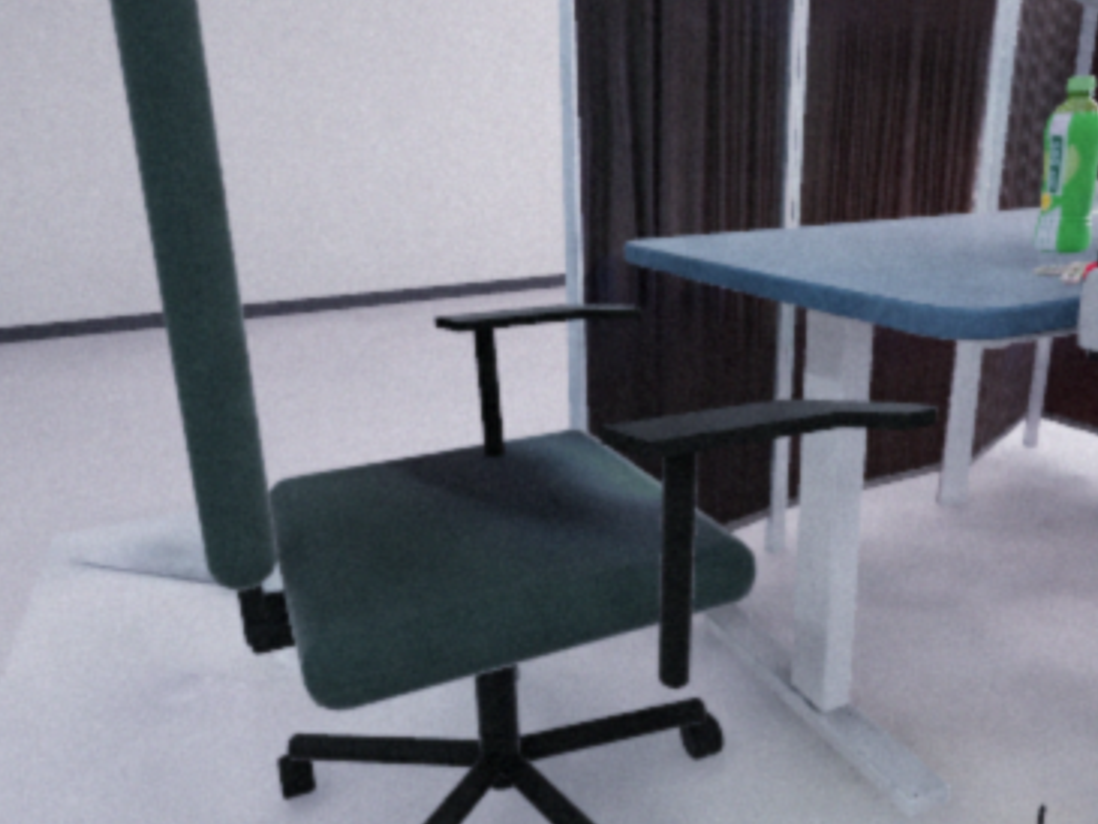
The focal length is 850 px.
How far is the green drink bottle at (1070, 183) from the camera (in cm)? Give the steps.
True size ≈ 19.5 cm
Endpoints: (1064, 252), (1079, 90)
Apparent size = √((1079 - 1064)² + (252 - 90)²) = 163 px
Distance from the camera = focal length · true size / apparent size = 850 · 19.5 / 163 = 101.7 cm
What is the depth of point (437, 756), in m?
1.098
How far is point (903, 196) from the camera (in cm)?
176.5
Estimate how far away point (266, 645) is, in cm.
89.1
